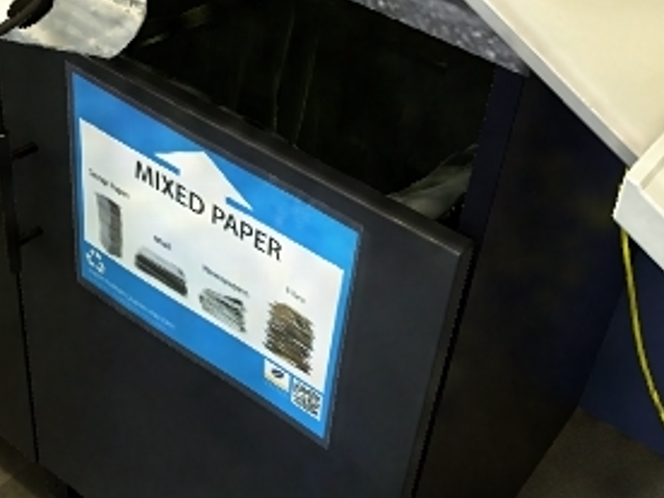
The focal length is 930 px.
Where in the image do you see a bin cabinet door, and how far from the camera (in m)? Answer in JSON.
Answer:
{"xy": [236, 458], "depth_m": 0.884}

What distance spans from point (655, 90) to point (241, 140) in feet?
1.232

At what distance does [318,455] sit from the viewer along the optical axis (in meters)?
0.801

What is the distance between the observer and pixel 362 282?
0.666 metres

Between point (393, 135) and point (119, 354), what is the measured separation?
405 mm

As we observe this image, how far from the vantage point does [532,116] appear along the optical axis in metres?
0.577

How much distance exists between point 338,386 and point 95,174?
27.0 centimetres

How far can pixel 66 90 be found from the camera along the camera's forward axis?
2.542 feet

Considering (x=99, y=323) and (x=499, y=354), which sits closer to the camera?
(x=499, y=354)

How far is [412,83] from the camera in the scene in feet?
3.467

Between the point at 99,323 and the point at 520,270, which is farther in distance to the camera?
the point at 99,323

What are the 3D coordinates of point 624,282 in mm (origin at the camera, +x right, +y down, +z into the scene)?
(403, 47, 1261)

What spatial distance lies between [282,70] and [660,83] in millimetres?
717

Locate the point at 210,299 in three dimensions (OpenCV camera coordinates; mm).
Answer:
(-98, 40, 785)

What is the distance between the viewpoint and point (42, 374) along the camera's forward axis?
1047mm

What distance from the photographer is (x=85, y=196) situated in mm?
825

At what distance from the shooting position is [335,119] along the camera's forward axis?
1142 mm
